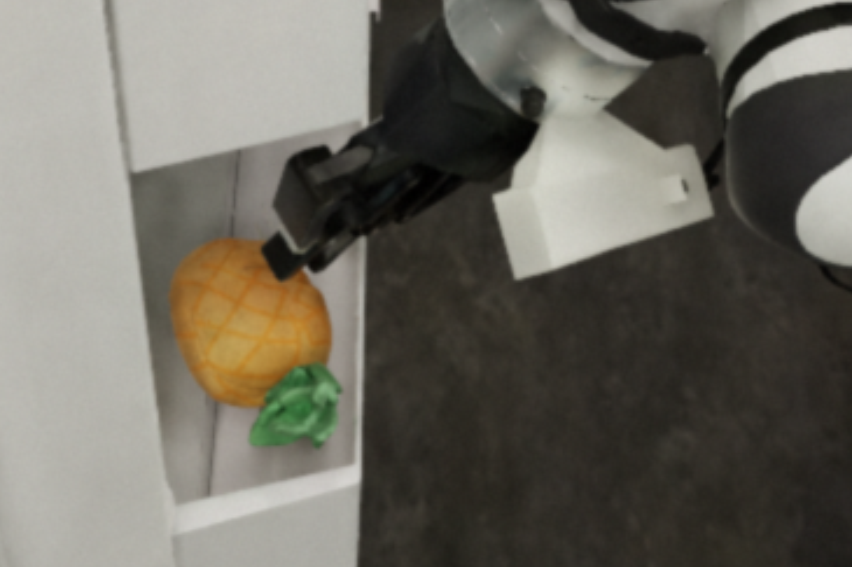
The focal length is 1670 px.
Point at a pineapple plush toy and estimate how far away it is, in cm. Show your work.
Pixel: (227, 355)
Endpoints: (193, 379), (329, 312)
Size in the image = sqrt((329 - 193)^2 + (379 - 312)^2) = 152 px
True size: about 7.7 cm
Distance = focal length * true size / size in the image = 1670 * 7.7 / 152 = 84.6 cm
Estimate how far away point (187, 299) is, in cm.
86.3
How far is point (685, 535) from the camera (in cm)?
188.6
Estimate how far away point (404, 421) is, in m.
1.955
